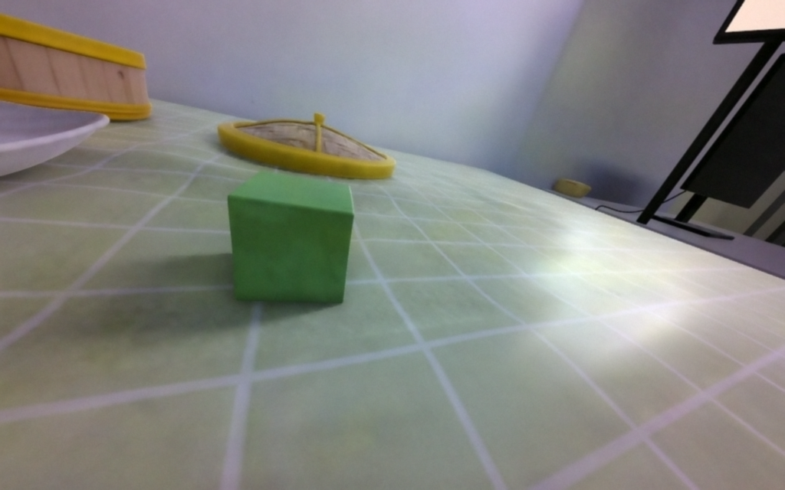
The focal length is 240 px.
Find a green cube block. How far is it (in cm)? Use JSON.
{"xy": [268, 233], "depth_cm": 7.1}
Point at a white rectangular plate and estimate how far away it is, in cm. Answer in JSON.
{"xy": [31, 128], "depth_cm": 14.0}
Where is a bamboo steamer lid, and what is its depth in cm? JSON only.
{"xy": [324, 144], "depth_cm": 27.2}
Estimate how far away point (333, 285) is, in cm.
8.4
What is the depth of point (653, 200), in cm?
65.9
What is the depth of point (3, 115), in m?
0.142
